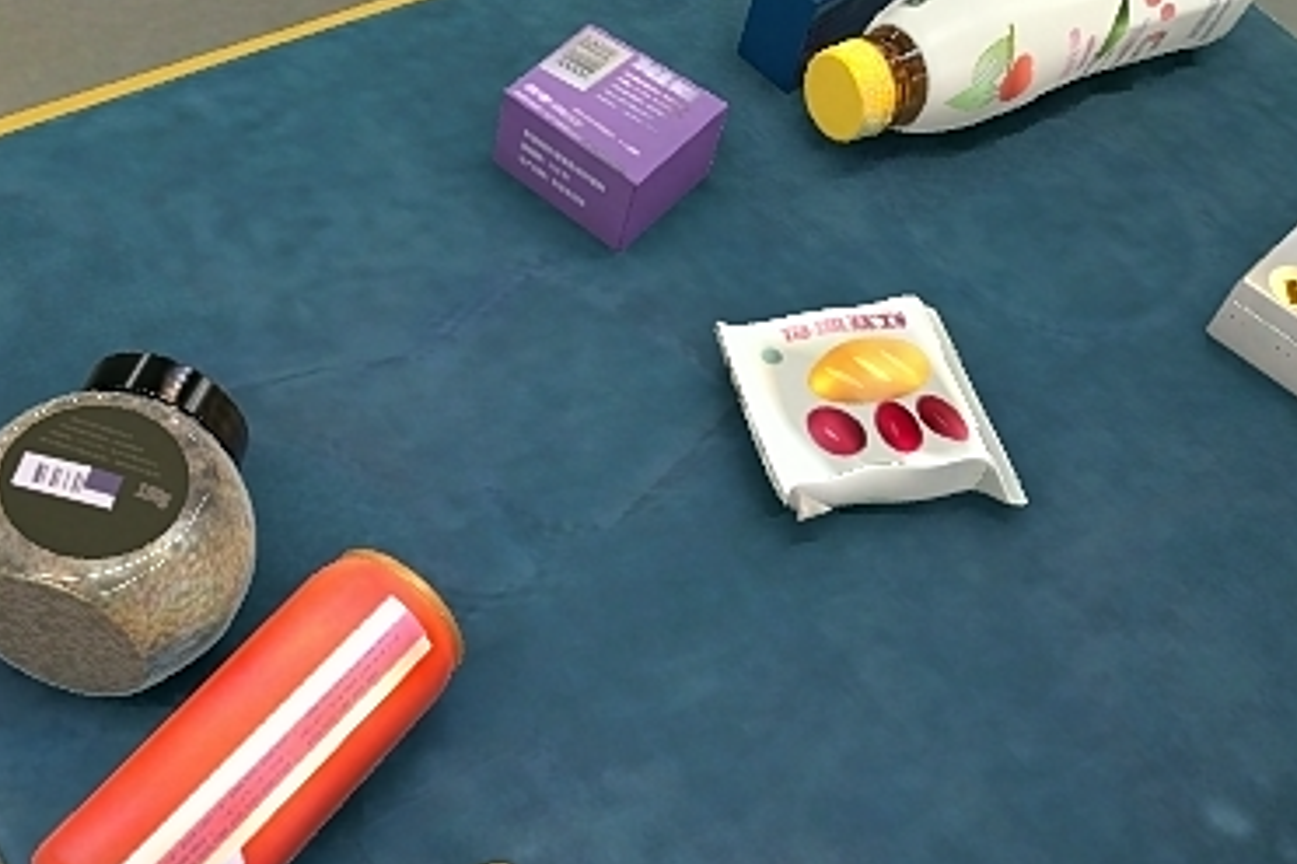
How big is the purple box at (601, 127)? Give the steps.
Real span ≈ 8.3 cm
Endpoints: (527, 73), (688, 190)
Apparent span = √((688 − 527)² + (190 − 73)²) = 199 px
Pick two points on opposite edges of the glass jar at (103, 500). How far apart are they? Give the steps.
Real span ≈ 9.7 cm
Endpoints: (103, 392), (103, 695)
Apparent span = 695 − 392 = 303 px
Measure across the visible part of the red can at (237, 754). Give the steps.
Real span ≈ 5.5 cm
Endpoints: (185, 701), (315, 832)
Apparent span = √((315 − 185)² + (832 − 701)²) = 185 px
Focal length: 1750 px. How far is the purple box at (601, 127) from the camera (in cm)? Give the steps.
Distance = focal length × real span / apparent span = 1750 × 8.3 / 199 = 73.0 cm
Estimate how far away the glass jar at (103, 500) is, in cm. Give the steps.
Distance = focal length × real span / apparent span = 1750 × 9.7 / 303 = 56.0 cm
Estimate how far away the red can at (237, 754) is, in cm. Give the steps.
Distance = focal length × real span / apparent span = 1750 × 5.5 / 185 = 52.0 cm
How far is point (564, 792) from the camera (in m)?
0.57
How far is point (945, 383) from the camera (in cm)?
65.3
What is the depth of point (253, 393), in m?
0.66
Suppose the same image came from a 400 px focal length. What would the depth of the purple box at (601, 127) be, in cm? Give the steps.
Distance = focal length × real span / apparent span = 400 × 8.3 / 199 = 16.7 cm
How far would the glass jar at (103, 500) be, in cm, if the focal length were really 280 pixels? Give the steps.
Distance = focal length × real span / apparent span = 280 × 9.7 / 303 = 9.0 cm
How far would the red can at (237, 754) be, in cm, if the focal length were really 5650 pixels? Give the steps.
Distance = focal length × real span / apparent span = 5650 × 5.5 / 185 = 168.0 cm
